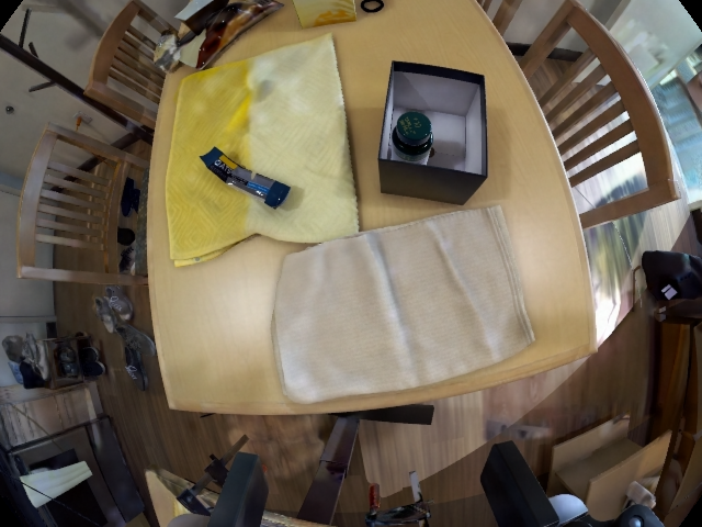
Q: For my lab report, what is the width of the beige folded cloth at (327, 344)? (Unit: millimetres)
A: 222 millimetres
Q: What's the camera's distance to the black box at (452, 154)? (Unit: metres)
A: 0.386 metres
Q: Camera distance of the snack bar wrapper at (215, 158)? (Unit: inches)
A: 15.3 inches
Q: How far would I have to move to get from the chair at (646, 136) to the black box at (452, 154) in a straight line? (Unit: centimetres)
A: 39.5 centimetres
